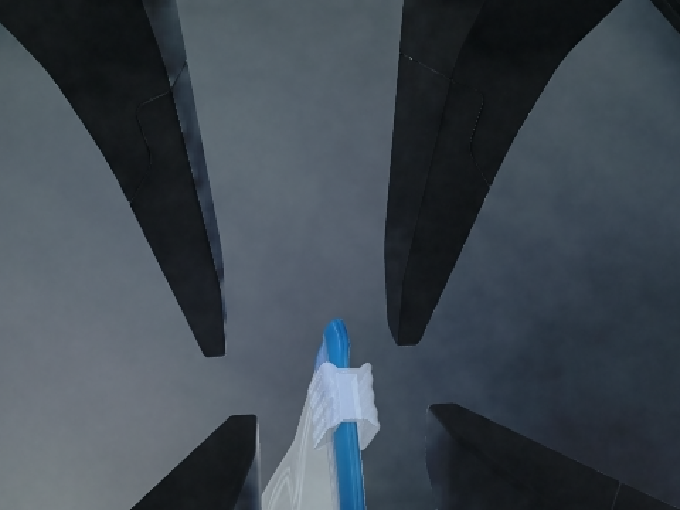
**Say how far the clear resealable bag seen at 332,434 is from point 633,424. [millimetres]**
Close to 206 millimetres.

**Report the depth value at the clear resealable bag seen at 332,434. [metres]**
About 0.132 metres.

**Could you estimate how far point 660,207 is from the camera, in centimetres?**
About 35.7 centimetres.

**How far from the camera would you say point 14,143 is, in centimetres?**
Around 36.0 centimetres.

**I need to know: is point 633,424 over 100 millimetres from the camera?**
Yes

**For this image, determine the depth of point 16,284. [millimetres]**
Around 316 millimetres.

